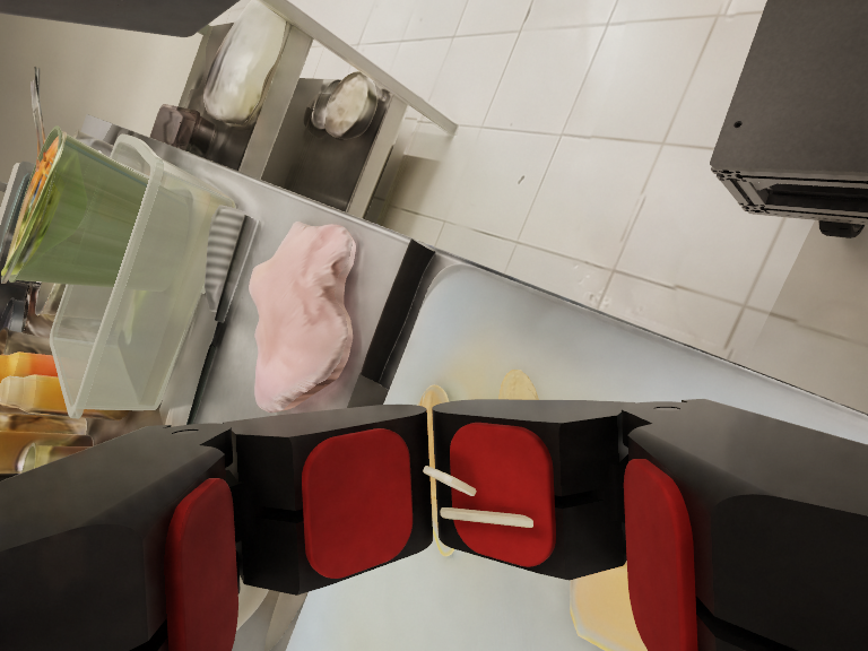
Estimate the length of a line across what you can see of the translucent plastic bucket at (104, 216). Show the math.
Physical size ≈ 16.8 cm
Edges: (61, 283), (111, 158)
Size in the image = sqrt((111 - 61)^2 + (283 - 158)^2) = 135 px
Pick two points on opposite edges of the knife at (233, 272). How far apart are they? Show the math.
Physical size ≈ 13.0 cm
Edges: (217, 320), (252, 217)
Size in the image = sqrt((252 - 217)^2 + (320 - 217)^2) = 109 px
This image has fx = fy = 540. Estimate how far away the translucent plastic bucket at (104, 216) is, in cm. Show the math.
Depth = focal length * physical size / size in the image = 540 * 16.8 / 135 = 67.2 cm
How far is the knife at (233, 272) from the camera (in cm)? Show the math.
Depth = focal length * physical size / size in the image = 540 * 13.0 / 109 = 64.4 cm
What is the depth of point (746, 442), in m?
0.096
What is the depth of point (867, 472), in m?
0.076
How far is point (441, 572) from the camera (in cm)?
31.2
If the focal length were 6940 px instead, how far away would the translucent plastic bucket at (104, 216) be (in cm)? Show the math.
Depth = focal length * physical size / size in the image = 6940 * 16.8 / 135 = 863.6 cm
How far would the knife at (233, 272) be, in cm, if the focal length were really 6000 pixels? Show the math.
Depth = focal length * physical size / size in the image = 6000 * 13.0 / 109 = 715.6 cm
